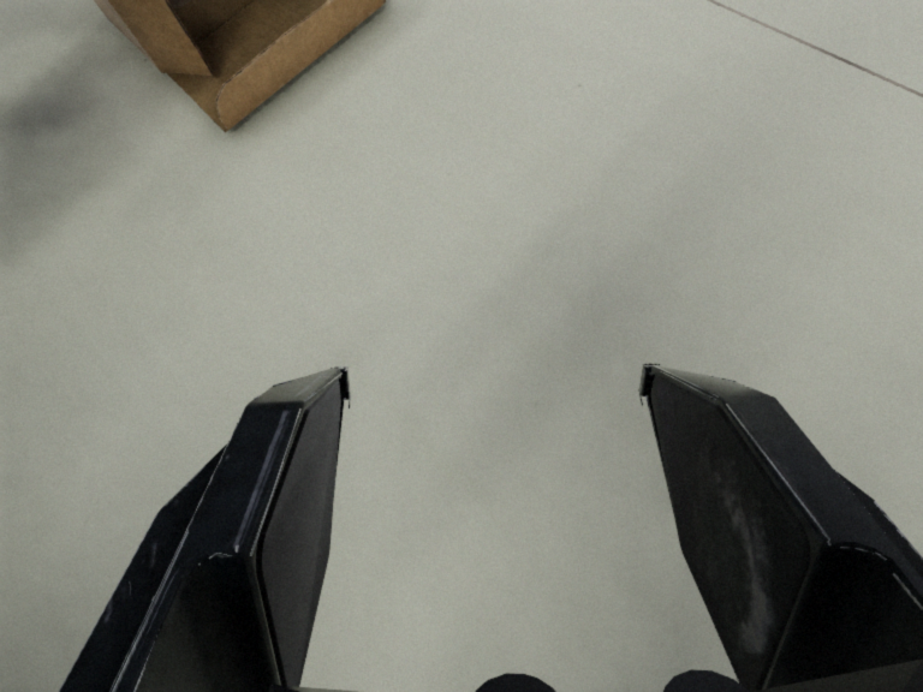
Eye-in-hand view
gripper to the spot at 535,446 move?? left right up down fwd back
In centimetres, please. Round it.
Answer:
2 cm right, then 7 cm down, then 7 cm forward
From the fingertips, how far forward (along the gripper axis) is the spot at 462,329? In centimetres, please. Round it.
Answer:
11 cm
What's the spacing between the jaw tips and the spot at 222,377? In centimetres, please. Round it.
Answer:
17 cm
